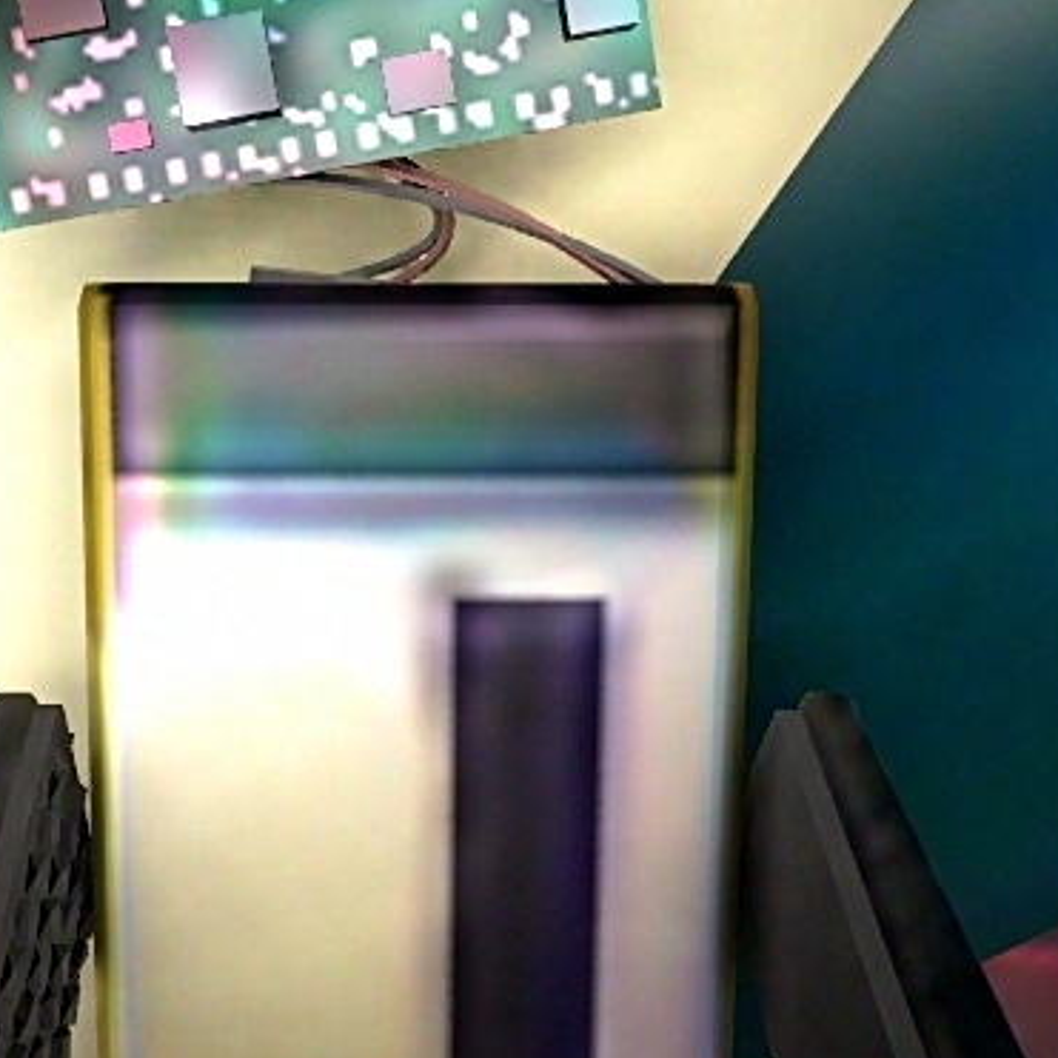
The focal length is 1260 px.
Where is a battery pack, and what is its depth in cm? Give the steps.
Location: (363, 951)
Edge pixels: (83, 540), (755, 443)
Span in the image = sqrt((755 - 83)^2 + (540 - 443)^2) = 679 px
Physical span ≈ 5.7 cm
Depth = focal length * physical span / span in the image = 1260 * 5.7 / 679 = 10.6 cm
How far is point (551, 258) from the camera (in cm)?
13.2
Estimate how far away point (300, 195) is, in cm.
13.1
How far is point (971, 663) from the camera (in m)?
0.139
